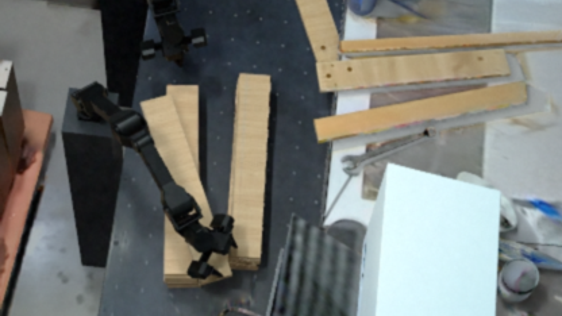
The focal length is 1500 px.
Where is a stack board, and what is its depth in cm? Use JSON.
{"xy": [247, 147], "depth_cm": 422.5}
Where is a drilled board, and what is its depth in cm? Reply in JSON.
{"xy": [427, 68], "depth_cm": 434.6}
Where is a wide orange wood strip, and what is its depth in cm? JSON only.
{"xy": [411, 116], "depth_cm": 427.3}
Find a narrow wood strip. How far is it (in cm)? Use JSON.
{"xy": [480, 38], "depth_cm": 440.0}
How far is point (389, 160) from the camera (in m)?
4.234
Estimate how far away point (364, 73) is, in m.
4.320
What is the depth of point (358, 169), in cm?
421.3
